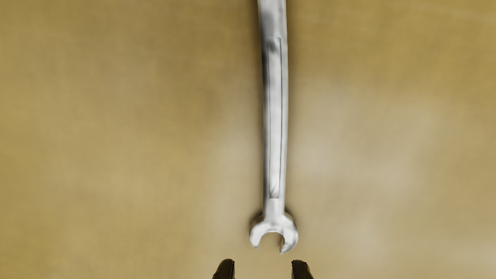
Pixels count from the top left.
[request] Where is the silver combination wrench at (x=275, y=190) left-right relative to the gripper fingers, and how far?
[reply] Right 0.008 m.
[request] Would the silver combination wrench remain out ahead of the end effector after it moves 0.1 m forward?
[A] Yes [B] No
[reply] [B] No
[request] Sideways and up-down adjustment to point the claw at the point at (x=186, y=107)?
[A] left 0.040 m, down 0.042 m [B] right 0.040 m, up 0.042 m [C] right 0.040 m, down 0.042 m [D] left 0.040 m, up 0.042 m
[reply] [D] left 0.040 m, up 0.042 m
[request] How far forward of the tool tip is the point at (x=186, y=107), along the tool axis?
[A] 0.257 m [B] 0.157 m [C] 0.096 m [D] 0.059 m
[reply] [D] 0.059 m
